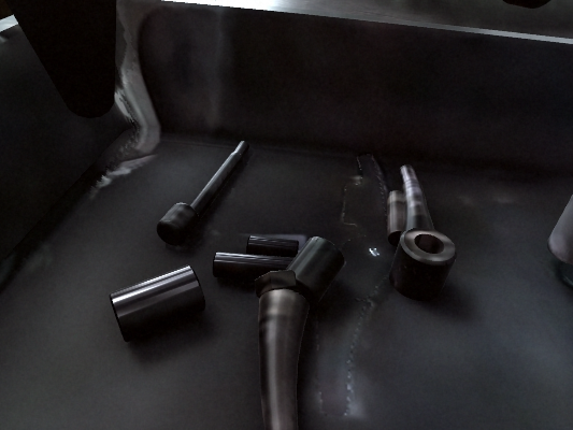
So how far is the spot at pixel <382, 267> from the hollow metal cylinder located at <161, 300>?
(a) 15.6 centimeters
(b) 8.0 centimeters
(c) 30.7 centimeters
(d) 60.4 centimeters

(b)

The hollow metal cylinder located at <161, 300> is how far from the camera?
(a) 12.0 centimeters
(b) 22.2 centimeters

(a)

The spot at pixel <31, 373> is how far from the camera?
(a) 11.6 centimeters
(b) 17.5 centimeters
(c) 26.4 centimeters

(a)

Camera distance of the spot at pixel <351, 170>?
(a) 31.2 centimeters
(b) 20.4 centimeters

(b)

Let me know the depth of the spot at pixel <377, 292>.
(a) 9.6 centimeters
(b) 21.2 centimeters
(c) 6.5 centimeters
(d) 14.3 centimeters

(d)

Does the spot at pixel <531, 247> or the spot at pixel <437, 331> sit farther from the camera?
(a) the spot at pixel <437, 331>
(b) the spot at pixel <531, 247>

(b)

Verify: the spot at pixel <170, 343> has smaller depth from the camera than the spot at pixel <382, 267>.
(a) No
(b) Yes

(b)

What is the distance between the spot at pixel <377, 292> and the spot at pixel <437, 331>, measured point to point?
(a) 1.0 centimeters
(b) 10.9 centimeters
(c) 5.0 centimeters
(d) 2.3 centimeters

(d)

